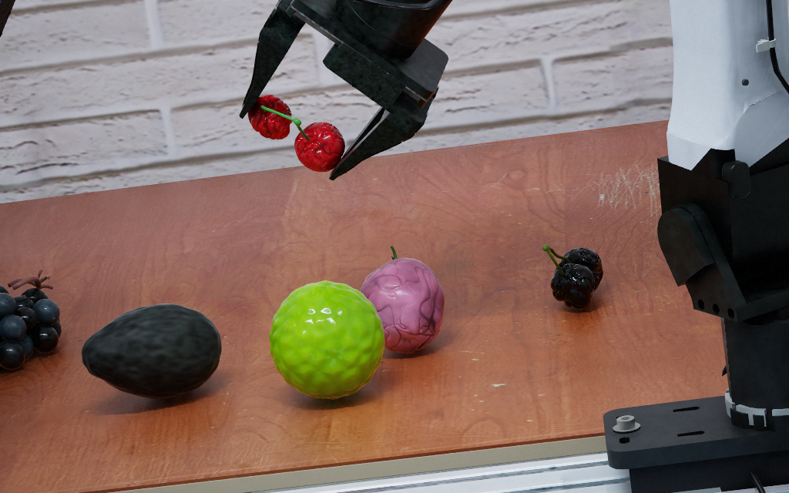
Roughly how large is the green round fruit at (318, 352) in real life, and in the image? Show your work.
Physical size ≈ 7.1 cm
Edges: (297, 391), (355, 288)
Size in pixels = √((355 - 297)² + (391 - 288)²) = 118 px
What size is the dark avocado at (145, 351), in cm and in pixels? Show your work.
Physical size ≈ 8.8 cm
Edges: (81, 351), (221, 351)
Size in pixels = 221 - 81 = 140 px
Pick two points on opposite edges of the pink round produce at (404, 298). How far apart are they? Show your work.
Physical size ≈ 5.8 cm
Edges: (388, 262), (425, 345)
Size in pixels = √((425 - 388)² + (345 - 262)²) = 91 px
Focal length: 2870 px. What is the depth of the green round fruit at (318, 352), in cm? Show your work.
Distance from the camera = focal length × physical size / size in pixels = 2870 × 7.1 / 118 = 172.7 cm
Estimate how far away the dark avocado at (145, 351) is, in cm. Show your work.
Distance from the camera = focal length × physical size / size in pixels = 2870 × 8.8 / 140 = 180.4 cm
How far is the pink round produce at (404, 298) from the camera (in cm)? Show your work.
Distance from the camera = focal length × physical size / size in pixels = 2870 × 5.8 / 91 = 182.9 cm
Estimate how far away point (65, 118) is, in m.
2.326
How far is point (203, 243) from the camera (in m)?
2.140
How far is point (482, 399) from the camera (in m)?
1.715
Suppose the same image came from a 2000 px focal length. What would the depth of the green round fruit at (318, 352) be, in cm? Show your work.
Distance from the camera = focal length × physical size / size in pixels = 2000 × 7.1 / 118 = 120.3 cm
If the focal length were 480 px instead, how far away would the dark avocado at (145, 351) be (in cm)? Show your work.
Distance from the camera = focal length × physical size / size in pixels = 480 × 8.8 / 140 = 30.2 cm
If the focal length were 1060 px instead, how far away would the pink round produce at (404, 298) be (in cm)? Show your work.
Distance from the camera = focal length × physical size / size in pixels = 1060 × 5.8 / 91 = 67.6 cm
